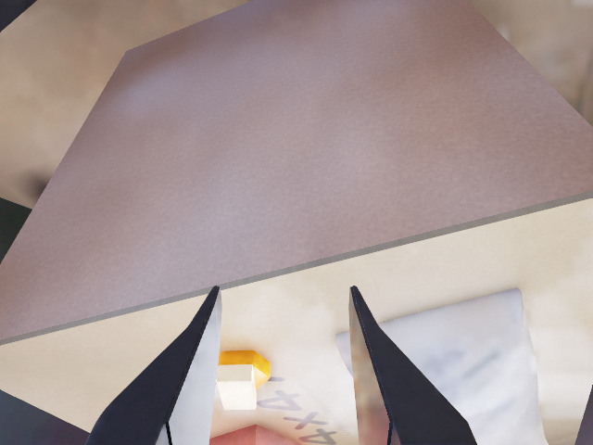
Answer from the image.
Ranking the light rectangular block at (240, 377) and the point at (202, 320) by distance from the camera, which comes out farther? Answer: The light rectangular block at (240, 377)
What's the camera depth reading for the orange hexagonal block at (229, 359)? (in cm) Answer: 36.8 centimeters
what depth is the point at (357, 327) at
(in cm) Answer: 16.6 centimeters
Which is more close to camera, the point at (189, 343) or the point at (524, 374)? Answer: The point at (189, 343)
